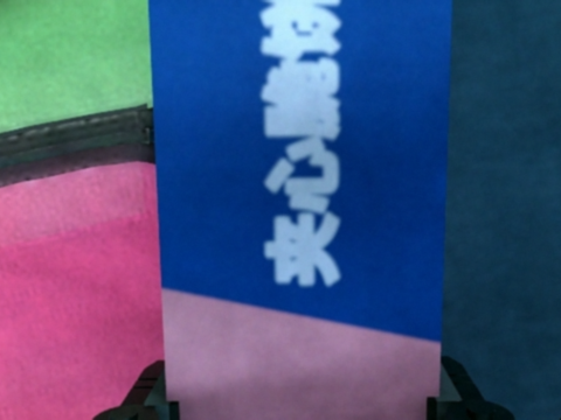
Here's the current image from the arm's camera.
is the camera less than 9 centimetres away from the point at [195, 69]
Nope.

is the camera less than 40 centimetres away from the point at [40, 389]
Yep.

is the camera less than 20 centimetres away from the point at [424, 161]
Yep.

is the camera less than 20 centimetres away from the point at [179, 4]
Yep.

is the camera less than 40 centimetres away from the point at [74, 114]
Yep.

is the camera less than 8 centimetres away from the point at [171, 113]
Nope.

